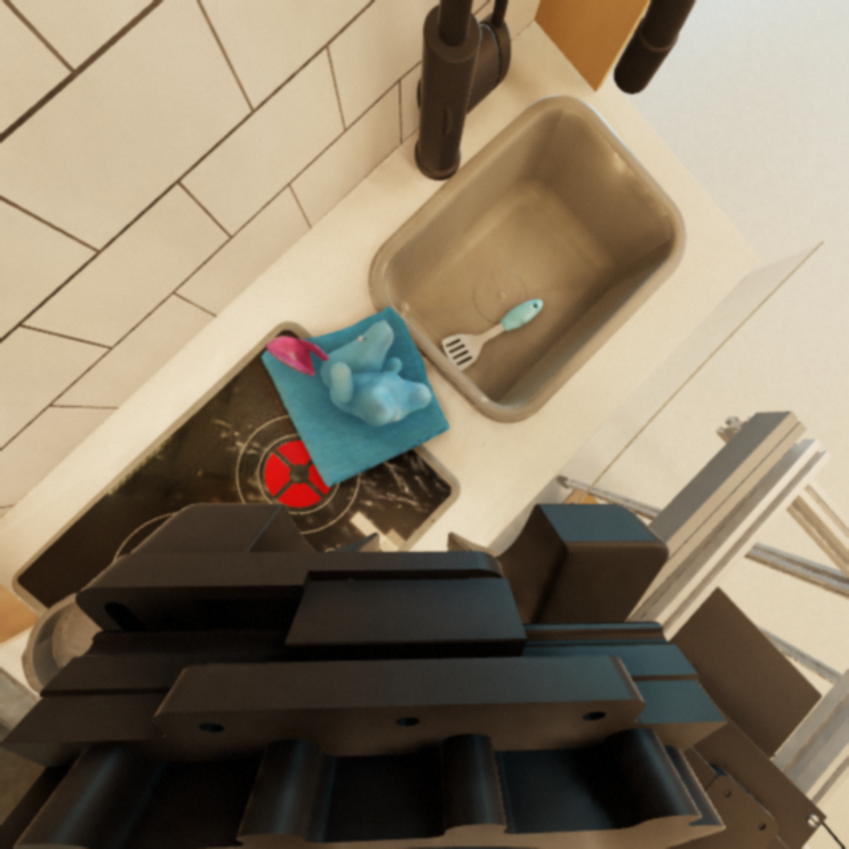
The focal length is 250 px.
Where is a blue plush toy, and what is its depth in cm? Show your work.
Location: (358, 377)
Edges: (330, 395), (387, 323)
Span in pixels = √((387 − 330)² + (395 − 323)²) = 92 px
Physical span ≈ 5.8 cm
Distance = focal length × physical span ÷ span in pixels = 250 × 5.8 ÷ 92 = 15.8 cm
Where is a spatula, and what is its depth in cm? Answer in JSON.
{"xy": [512, 316], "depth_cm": 26.5}
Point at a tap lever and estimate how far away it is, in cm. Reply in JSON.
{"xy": [496, 25], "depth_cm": 15.1}
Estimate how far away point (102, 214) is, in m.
0.110
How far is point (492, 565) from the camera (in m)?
0.038
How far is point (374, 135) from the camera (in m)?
0.178
